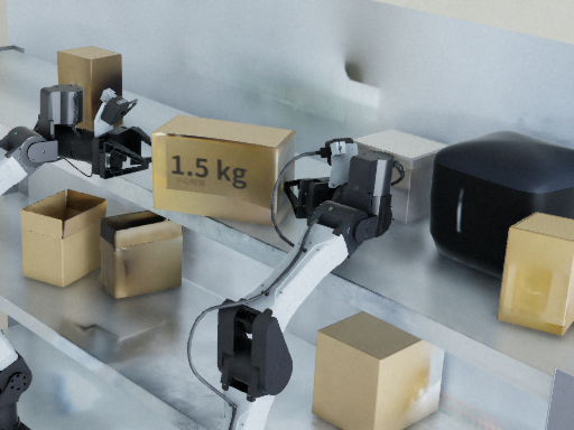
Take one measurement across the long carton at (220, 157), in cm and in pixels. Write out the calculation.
True size ≈ 17.2 cm
Endpoints: (212, 217), (226, 120)
Size in pixels = √((226 − 212)² + (217 − 120)²) = 98 px
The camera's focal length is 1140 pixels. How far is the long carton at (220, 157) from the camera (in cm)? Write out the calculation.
Distance = focal length × true size / size in pixels = 1140 × 17.2 / 98 = 200.1 cm
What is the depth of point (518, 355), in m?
1.503
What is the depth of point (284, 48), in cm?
226.6
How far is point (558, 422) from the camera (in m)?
1.455
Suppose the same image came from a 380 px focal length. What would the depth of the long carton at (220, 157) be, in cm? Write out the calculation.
Distance = focal length × true size / size in pixels = 380 × 17.2 / 98 = 66.7 cm
